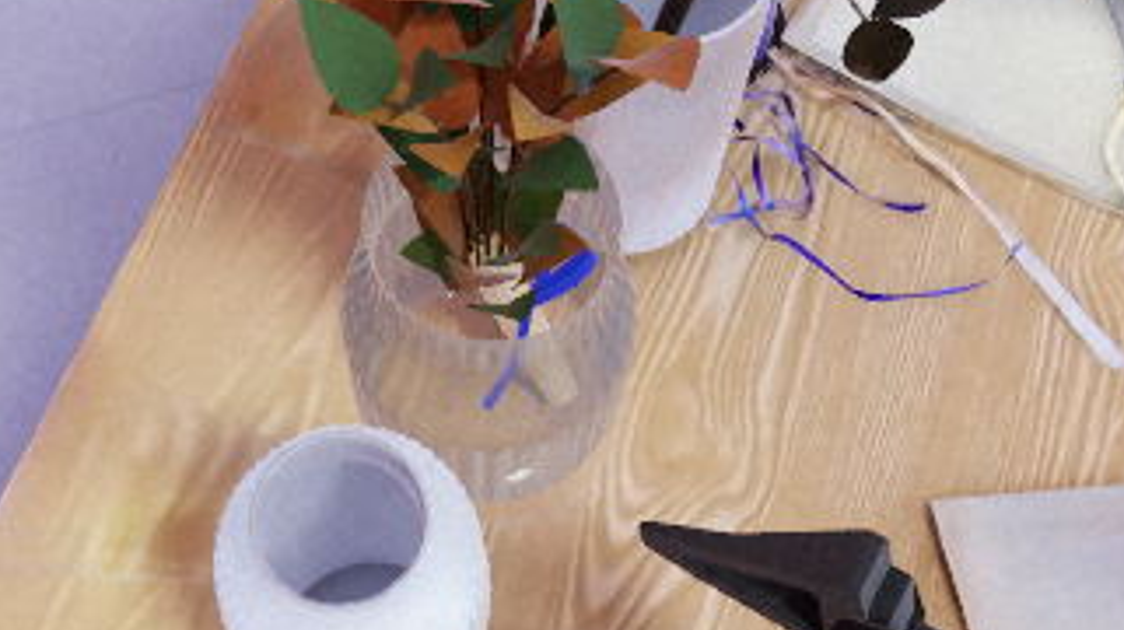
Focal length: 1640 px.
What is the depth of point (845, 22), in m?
0.867
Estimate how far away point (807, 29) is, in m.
0.869
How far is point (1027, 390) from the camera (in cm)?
77.8
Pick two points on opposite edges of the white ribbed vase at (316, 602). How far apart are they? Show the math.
Real size: about 9.2 cm
Edges: (217, 602), (490, 602)
Apparent size = 490 - 217 = 273 px
